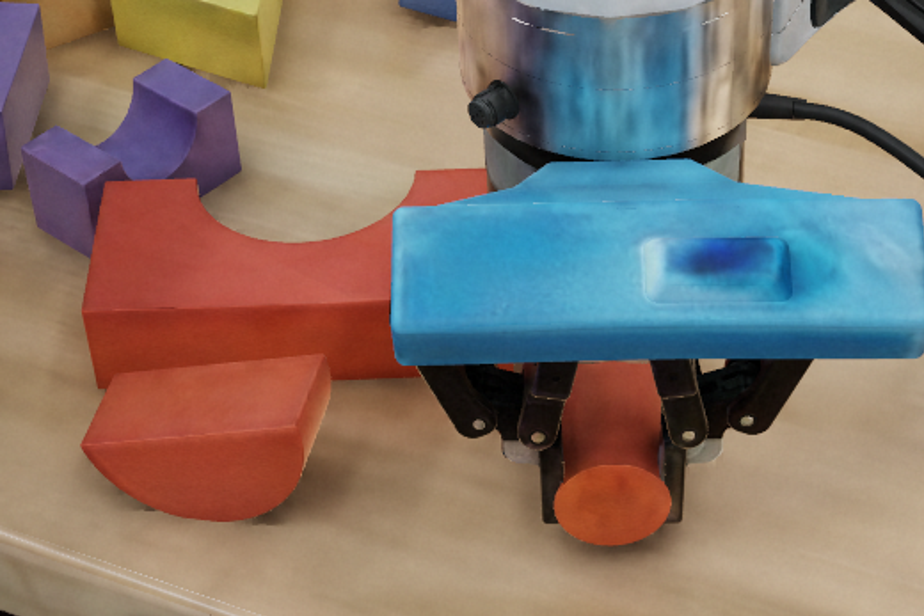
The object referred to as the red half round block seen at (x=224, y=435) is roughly eighty millimetres long.
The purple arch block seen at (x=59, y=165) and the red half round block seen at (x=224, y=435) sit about one hundred sixty-nine millimetres from each other.
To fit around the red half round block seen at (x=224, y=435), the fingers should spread fifty-three millimetres.
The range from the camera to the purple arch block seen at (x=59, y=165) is nine hundred twelve millimetres.
